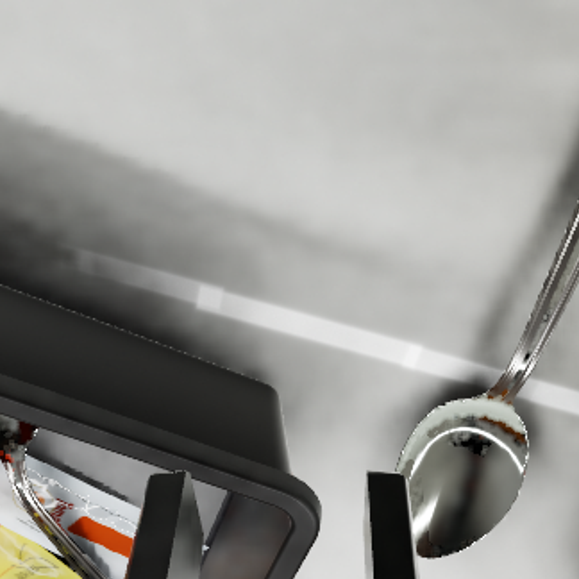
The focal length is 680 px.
Where along the depth axis is pixel (x=243, y=81), counting from the camera, in cm? Answer in a sentence. Pixel (x=243, y=81) sits about 15.5 centimetres away.
Can you tell if pixel (x=129, y=276) is closer to the camera than pixel (x=8, y=545)? Answer yes or no. yes
farther from camera: pixel (x=402, y=24) or pixel (x=528, y=522)? Tell me briefly. Farther: pixel (x=528, y=522)
how far is pixel (x=528, y=522) from pixel (x=8, y=545) in real life
(Unit: cm) Tell me briefly. 17.4 centimetres
I'd like to know which is nearer the camera: pixel (x=54, y=170) or pixel (x=372, y=447). Answer in a sentence. I'd say pixel (x=54, y=170).
